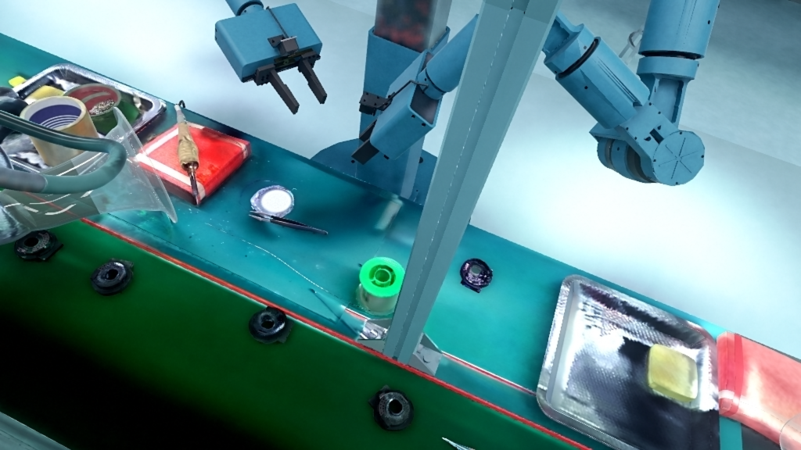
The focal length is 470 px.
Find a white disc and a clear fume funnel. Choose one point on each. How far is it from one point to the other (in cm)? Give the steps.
White disc: pixel (277, 206), depth ~ 77.1 cm
Clear fume funnel: pixel (132, 176), depth ~ 61.4 cm
Offset in the image plane ~ 15.1 cm
Depth offset = 77.1 - 61.4 = 15.7 cm
Straight-line distance = sqrt(offset in the image plane**2 + depth offset**2) = sqrt(15.1**2 + 15.7**2) = 21.8 cm
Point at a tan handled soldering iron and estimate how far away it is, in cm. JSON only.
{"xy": [189, 159], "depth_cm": 72.6}
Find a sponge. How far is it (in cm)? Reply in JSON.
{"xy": [673, 373], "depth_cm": 66.5}
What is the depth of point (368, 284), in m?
0.643
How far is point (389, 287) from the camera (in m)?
0.645
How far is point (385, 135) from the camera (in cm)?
61.3
